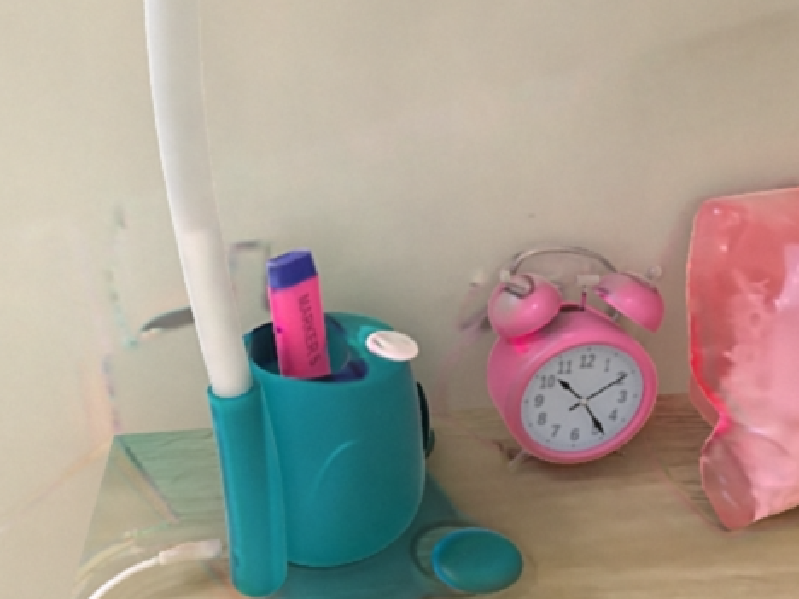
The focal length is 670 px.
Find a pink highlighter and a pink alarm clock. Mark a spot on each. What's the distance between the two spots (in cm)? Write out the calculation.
Pink highlighter: pixel (308, 362), depth ~ 32.1 cm
Pink alarm clock: pixel (606, 379), depth ~ 36.3 cm
Offset in the image plane ~ 16.0 cm
Depth offset = 36.3 - 32.1 = 4.2 cm
Straight-line distance = sqrt(offset in the image plane**2 + depth offset**2) = sqrt(16.0**2 + 4.2**2) = 16.5 cm
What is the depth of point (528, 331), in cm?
35.4
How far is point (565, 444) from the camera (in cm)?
37.7
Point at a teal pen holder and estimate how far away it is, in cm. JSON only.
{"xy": [299, 483], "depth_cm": 30.5}
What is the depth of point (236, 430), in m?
0.28
